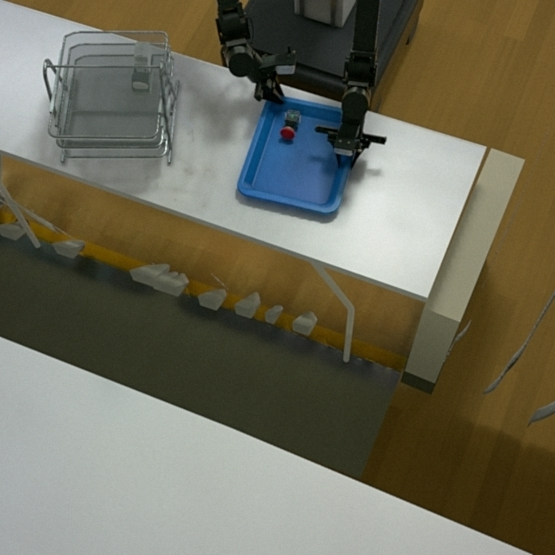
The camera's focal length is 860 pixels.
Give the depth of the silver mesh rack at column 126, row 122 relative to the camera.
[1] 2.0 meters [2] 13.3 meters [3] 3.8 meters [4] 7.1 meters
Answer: 1
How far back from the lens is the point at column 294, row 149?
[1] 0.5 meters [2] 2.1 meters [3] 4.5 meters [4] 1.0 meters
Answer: 2
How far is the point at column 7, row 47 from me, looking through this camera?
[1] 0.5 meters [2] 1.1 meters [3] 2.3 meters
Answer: 3
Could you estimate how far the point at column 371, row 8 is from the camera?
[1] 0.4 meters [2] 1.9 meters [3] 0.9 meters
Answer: 2
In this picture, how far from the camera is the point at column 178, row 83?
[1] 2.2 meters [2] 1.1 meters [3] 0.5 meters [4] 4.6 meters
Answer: 1
